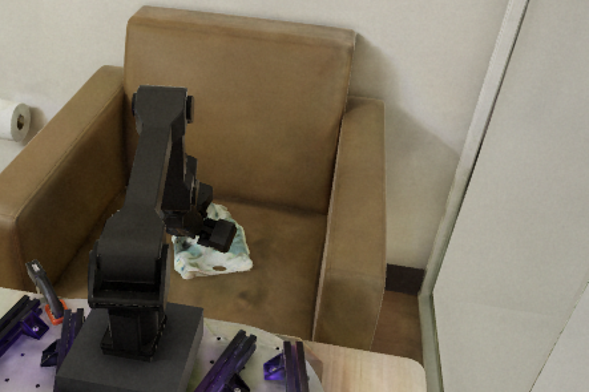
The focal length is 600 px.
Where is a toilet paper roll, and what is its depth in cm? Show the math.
Location: (3, 116)
Edges: (0, 139), (7, 99)
Size in pixels = √((7 - 0)² + (139 - 99)²) = 41 px
Real size ≈ 11.8 cm
Depth = focal length · real size / size in pixels = 600 · 11.8 / 41 = 172.7 cm
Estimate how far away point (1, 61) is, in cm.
174.4
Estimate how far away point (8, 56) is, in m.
1.73
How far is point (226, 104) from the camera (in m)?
1.46
